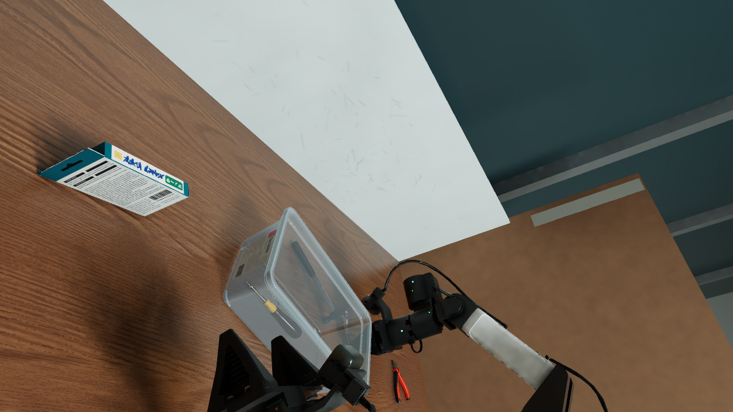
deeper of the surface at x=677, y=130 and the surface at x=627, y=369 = surface at x=677, y=130
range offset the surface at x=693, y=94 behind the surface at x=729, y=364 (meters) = 0.34
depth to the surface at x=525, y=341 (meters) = 1.45
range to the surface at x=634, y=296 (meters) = 1.38
